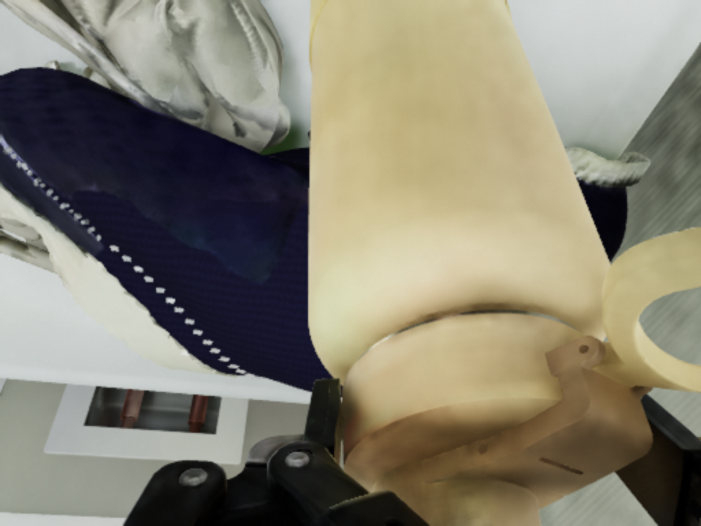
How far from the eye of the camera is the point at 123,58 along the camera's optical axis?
33.5 cm

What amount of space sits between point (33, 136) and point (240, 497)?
29.2 cm

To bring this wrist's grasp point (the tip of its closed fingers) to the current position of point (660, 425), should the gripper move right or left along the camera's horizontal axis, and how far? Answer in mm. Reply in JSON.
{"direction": "right", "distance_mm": 37}

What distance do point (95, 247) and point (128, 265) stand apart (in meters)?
0.024

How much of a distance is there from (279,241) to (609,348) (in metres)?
0.238

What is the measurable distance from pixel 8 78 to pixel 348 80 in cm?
24.9

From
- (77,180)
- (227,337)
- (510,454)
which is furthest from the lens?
(227,337)

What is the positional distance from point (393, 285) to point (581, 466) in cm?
5.8

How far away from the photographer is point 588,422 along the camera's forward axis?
0.117m

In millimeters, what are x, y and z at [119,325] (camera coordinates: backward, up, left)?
(-406, -44, 161)

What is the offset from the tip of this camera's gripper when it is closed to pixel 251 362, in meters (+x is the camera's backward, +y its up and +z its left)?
(-0.221, -0.027, 0.098)

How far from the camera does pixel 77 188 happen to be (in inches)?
12.98

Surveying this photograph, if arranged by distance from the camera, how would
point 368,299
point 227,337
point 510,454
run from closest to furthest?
1. point 510,454
2. point 368,299
3. point 227,337

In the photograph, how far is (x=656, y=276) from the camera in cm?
9.3

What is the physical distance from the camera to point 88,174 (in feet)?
1.073

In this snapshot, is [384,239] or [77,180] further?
[77,180]

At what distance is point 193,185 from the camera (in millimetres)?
337

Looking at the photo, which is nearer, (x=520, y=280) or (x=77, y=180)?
(x=520, y=280)

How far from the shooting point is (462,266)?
13.6 centimetres

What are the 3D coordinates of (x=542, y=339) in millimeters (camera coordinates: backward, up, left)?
(-130, -17, -43)

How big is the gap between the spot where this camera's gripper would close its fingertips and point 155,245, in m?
0.229

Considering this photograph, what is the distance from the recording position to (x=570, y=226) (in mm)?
144

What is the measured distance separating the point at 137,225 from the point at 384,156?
8.52 inches

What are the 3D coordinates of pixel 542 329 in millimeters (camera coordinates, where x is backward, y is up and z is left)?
(-132, -15, -44)

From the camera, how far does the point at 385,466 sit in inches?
5.49

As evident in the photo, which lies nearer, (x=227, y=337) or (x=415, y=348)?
(x=415, y=348)

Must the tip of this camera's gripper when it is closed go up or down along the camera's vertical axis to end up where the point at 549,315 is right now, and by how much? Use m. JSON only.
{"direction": "up", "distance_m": 0.026}
